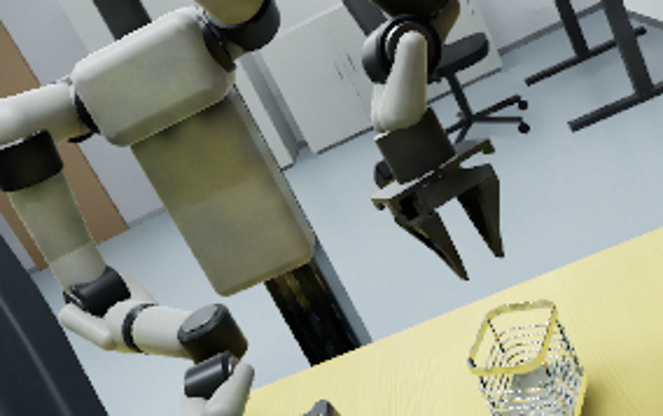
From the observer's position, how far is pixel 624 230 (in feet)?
7.760

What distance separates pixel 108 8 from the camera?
3.194 ft

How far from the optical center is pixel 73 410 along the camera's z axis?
2265 mm

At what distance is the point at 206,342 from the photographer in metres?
0.780

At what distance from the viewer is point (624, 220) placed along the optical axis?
2.416m

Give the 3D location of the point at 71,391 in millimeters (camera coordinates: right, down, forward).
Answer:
(-821, 576, 2281)

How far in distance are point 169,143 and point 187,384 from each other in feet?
1.295

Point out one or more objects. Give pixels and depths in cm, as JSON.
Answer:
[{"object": "wire cutlery holder", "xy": [524, 412], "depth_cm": 74.9}]

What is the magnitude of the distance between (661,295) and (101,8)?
0.797 metres

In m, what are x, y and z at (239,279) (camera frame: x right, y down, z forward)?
(-0.140, 0.107, 1.097)

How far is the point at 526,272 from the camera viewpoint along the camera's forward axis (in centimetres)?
241.5

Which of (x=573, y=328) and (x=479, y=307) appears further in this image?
(x=479, y=307)

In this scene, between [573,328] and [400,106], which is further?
[573,328]

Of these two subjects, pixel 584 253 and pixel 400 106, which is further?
pixel 584 253

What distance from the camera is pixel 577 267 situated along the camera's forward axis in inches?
37.84

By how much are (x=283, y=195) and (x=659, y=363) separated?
21.47 inches

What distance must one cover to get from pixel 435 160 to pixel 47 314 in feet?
6.480

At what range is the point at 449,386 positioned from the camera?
86.3 centimetres
